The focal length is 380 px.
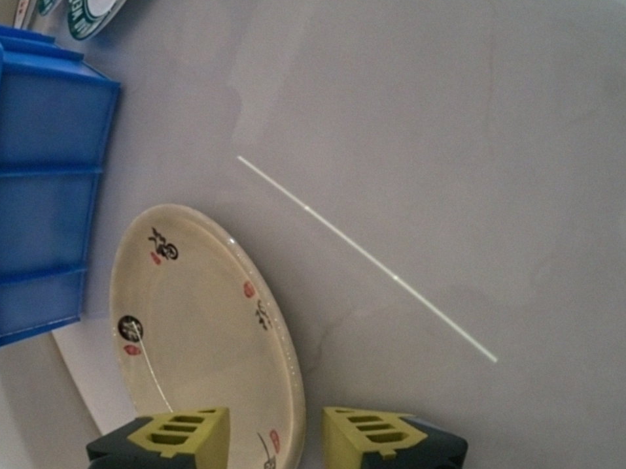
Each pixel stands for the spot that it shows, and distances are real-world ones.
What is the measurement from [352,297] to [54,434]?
40.2 cm

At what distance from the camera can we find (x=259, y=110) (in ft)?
0.492

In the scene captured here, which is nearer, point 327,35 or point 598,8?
point 598,8

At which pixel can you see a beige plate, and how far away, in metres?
(201, 283), 0.171 metres

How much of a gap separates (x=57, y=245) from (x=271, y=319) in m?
0.218

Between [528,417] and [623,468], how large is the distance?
0.041m

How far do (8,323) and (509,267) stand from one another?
0.341 meters

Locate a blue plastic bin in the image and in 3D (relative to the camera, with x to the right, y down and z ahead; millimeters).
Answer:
[23,281], at (-216, 35, 223)

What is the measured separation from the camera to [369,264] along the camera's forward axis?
0.414 ft

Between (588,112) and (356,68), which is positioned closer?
(588,112)

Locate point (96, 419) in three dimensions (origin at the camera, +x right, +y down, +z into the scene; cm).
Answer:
(-22.5, 19.8, 32.0)

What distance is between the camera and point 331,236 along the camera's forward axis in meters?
0.134

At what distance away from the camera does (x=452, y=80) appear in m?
0.103

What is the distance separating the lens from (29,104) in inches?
6.87

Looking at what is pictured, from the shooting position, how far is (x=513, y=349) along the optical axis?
0.099 meters

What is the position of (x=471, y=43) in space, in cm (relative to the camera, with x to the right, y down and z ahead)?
(4.9, -5.7, 9.8)

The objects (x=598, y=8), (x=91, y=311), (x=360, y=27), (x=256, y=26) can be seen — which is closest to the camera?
(x=598, y=8)

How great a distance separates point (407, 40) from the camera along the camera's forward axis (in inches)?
4.34

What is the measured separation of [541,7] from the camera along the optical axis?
3.28 inches
